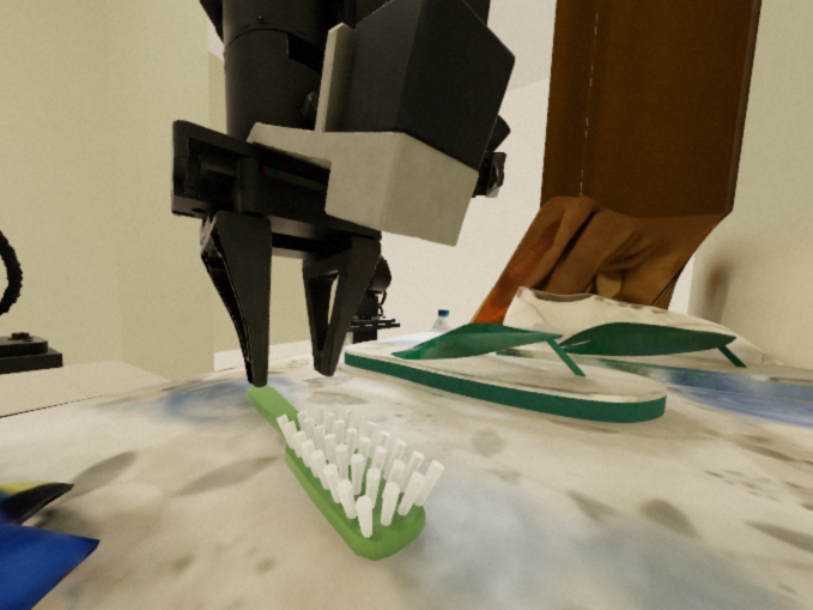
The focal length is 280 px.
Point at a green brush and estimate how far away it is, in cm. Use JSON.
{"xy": [332, 478], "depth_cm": 7.7}
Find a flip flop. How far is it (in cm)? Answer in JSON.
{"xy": [639, 346], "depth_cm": 26.4}
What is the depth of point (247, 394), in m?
0.175
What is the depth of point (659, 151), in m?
0.488
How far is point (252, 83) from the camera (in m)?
0.120
